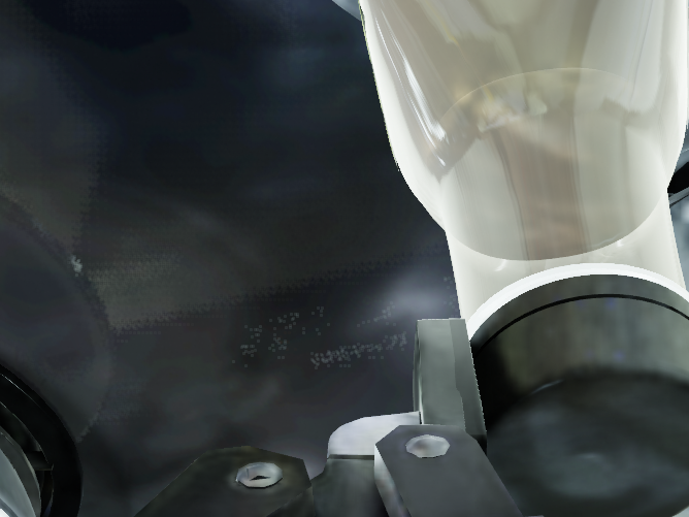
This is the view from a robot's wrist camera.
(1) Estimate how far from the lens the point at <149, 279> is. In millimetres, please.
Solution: 477 millimetres
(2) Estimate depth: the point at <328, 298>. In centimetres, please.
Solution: 48.2 centimetres
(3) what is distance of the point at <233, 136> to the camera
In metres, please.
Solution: 0.427 metres
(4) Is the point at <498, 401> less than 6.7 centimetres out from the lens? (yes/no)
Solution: no
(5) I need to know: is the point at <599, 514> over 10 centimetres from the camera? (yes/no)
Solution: yes
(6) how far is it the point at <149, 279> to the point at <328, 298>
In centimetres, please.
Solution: 7.6 centimetres
